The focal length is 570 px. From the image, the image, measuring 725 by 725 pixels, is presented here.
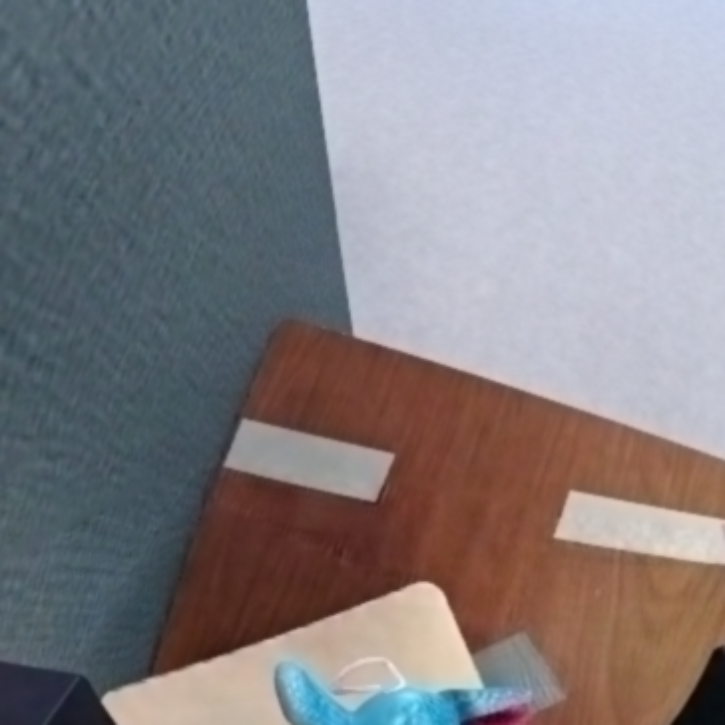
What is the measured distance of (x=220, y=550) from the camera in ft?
1.002

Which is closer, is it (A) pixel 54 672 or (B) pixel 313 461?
(A) pixel 54 672

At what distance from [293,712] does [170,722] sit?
111 millimetres

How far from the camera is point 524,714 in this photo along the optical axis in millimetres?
128

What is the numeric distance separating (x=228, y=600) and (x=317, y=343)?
6.35 inches

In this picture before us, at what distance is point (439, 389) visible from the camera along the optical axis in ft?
1.092

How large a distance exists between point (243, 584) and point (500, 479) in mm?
158

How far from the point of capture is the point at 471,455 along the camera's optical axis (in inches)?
12.52

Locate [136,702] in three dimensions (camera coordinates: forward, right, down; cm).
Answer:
(18.7, -9.3, 13.4)

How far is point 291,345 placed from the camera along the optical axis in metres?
0.347

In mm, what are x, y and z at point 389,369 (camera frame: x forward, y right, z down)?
(339, 16, 4)

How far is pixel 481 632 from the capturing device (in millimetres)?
282

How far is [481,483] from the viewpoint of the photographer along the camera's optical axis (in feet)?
1.024

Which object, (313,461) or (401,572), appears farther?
(313,461)

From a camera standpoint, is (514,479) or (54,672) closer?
(54,672)

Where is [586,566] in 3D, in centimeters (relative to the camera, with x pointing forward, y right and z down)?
(29.1, 12.8, 11.5)

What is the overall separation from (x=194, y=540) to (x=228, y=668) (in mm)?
125

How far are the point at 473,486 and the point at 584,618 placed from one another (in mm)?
101

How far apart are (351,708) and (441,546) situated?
0.129m

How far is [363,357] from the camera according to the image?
13.48 inches

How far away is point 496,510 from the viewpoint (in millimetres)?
306
